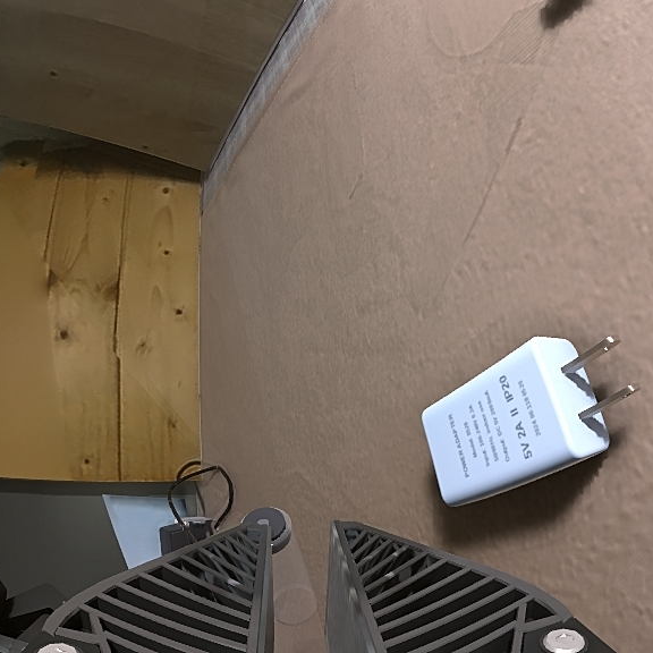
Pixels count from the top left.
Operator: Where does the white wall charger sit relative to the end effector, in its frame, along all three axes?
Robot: 65mm to the right, 36mm up and 14mm forward
